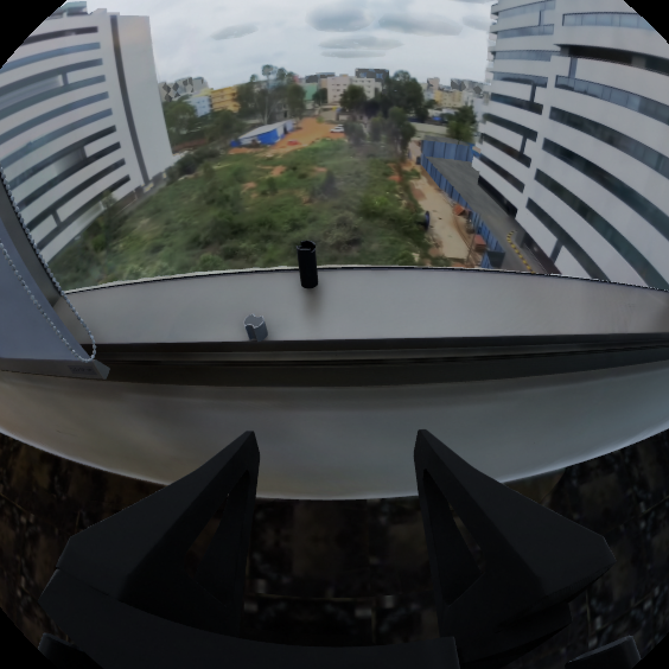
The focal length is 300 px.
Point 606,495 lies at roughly 941 millimeters from the camera.
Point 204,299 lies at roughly 391 millimeters from the camera.
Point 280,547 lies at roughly 995 millimeters from the camera.
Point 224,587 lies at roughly 66 millimeters from the camera.
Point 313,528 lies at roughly 1051 millimeters from the camera.
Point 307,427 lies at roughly 565 millimeters from the camera.
